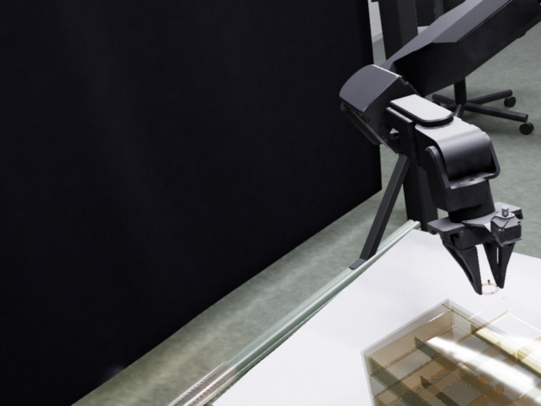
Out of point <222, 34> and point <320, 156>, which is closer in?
Point <222, 34>.
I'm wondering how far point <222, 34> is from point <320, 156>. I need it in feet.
1.9 feet.
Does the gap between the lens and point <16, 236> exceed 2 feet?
Yes.
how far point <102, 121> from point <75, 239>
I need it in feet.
1.0 feet.
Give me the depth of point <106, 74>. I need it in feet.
4.8 feet.
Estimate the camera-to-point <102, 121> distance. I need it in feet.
4.8 feet.
